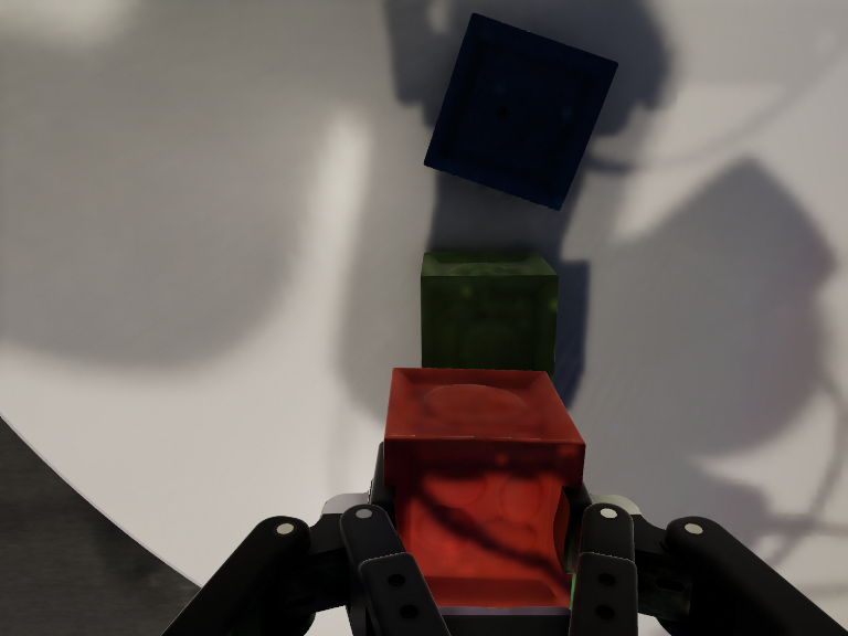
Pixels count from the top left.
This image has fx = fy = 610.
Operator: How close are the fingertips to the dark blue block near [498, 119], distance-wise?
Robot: 12.3 cm
